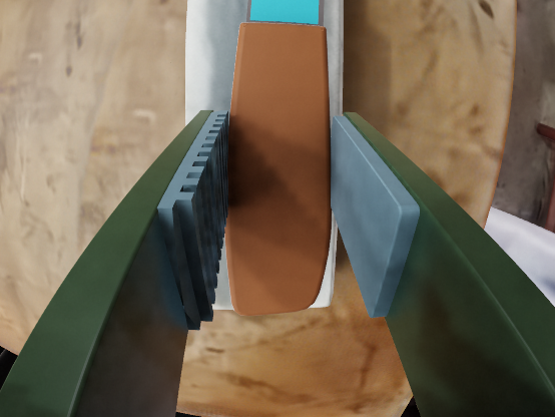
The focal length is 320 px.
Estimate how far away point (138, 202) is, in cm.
3.6
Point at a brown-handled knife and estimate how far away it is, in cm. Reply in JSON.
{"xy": [266, 121], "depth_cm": 7.7}
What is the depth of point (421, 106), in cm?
15.0
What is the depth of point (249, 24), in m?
0.07
